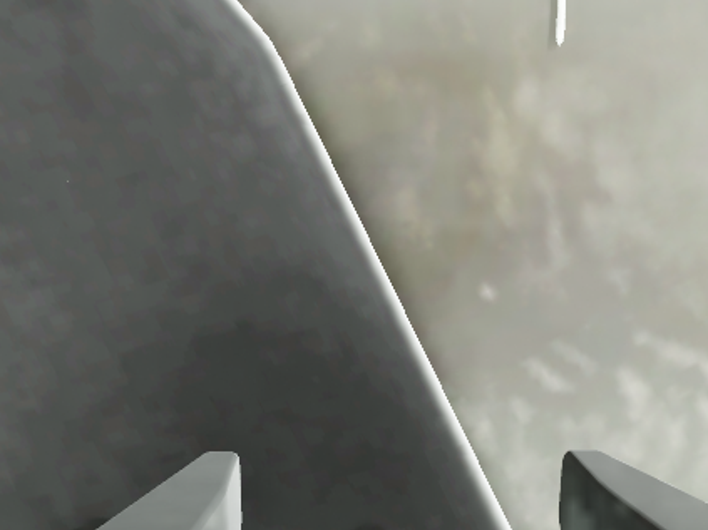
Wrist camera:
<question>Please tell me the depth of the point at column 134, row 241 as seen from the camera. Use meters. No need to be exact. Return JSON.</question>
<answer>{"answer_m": 0.12}</answer>
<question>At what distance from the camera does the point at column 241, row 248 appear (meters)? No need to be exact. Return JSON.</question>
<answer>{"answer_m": 0.12}</answer>
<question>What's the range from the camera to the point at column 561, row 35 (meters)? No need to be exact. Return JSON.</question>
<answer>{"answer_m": 0.12}</answer>
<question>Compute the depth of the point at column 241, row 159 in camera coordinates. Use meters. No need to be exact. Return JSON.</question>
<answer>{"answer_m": 0.12}</answer>
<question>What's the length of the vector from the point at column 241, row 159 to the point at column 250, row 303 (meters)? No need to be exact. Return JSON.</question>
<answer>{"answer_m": 0.02}</answer>
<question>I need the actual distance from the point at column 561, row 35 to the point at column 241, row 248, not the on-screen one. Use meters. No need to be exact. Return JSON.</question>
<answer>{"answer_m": 0.05}</answer>
